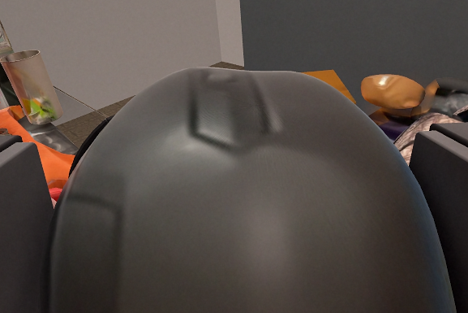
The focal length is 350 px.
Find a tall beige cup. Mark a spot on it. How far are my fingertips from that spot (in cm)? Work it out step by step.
Where the fingertips would meet: pixel (228, 202), depth ≈ 6.7 cm
Tall beige cup: pixel (35, 97), depth ≈ 70.4 cm
Forward = object depth - fingertip depth = 70.4 - 6.7 = 63.7 cm
Right of the fingertips ≈ -38.1 cm
Down from the fingertips ≈ -17.3 cm
Total distance = √(forward² + right² + down²) = √(63.7² + (-38.1)² + (-17.3)²) = 76.2 cm
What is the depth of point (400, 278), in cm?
3.8
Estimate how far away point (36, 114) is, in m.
0.72
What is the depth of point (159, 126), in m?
0.06
